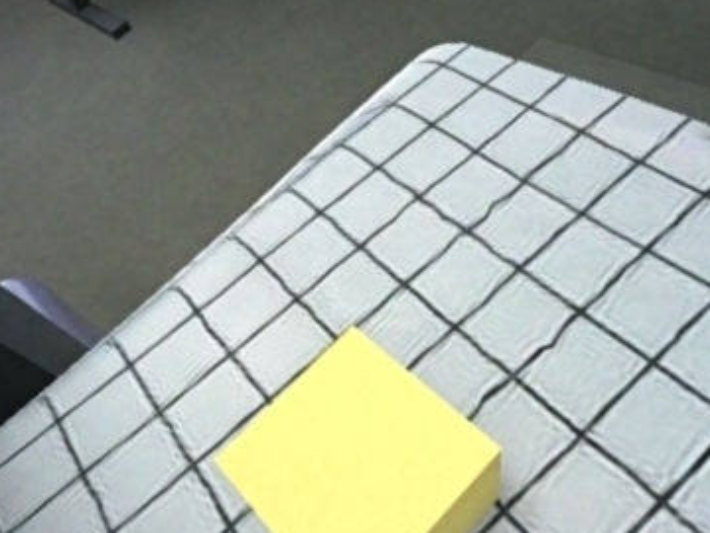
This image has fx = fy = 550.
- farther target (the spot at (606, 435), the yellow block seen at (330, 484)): the spot at (606, 435)
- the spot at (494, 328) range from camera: 0.271 metres
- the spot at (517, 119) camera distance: 0.347 metres
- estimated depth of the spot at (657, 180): 0.299 metres
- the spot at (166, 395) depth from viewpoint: 0.286 metres
